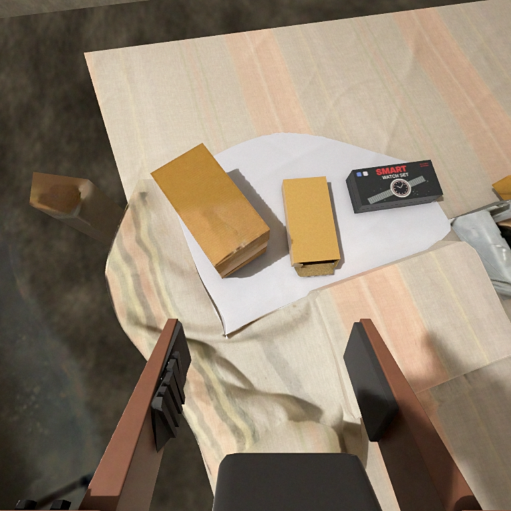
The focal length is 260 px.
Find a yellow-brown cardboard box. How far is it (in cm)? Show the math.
Position in the image: (318, 231)
Opposite edges: (305, 177), (317, 275)
Size in pixels = √((317 - 305)² + (275 - 177)²) = 99 px
Actual size ≈ 22.6 cm
Distance = focal length × actual size / size in pixels = 260 × 22.6 / 99 = 59.4 cm
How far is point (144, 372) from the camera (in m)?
0.089
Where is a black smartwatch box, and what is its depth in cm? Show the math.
Position in the image: (402, 185)
Opposite edges: (352, 190), (437, 178)
Size in pixels = √((437 - 352)² + (190 - 178)²) = 86 px
Actual size ≈ 19.6 cm
Distance = focal length × actual size / size in pixels = 260 × 19.6 / 86 = 59.3 cm
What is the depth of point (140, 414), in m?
0.078
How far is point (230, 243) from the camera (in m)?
0.437
